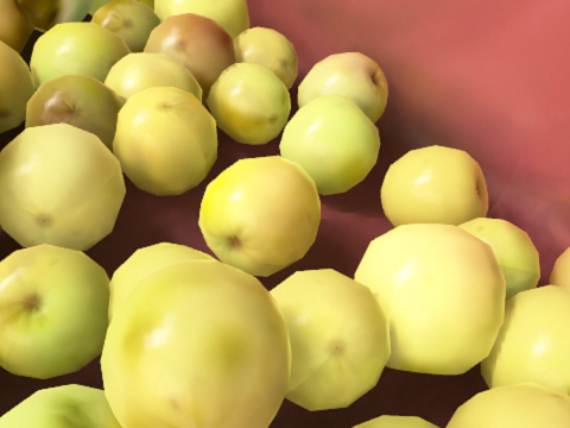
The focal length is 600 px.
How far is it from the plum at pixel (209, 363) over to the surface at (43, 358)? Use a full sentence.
The straight-line distance between the plum at pixel (209, 363) and the surface at (43, 358) is 4.7 cm.
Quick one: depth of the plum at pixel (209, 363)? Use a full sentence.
The plum at pixel (209, 363) sits 9.6 cm from the camera.
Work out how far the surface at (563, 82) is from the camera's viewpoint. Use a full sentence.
In this image, the depth of the surface at (563, 82) is roughly 18.1 cm.
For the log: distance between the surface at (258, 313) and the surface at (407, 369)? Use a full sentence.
The surface at (258, 313) and the surface at (407, 369) sit about 5.3 cm from each other.
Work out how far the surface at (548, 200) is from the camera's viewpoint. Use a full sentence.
From where the picture was taken, the surface at (548, 200) is about 20.1 cm away.
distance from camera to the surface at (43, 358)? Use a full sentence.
Along the camera's viewing axis, the surface at (43, 358) is 12.4 cm out.
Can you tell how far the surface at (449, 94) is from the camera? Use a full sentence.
The estimated depth of the surface at (449, 94) from the camera is 20.9 cm.
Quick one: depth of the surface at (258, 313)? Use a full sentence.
From where the picture was taken, the surface at (258, 313) is about 10.5 cm away.
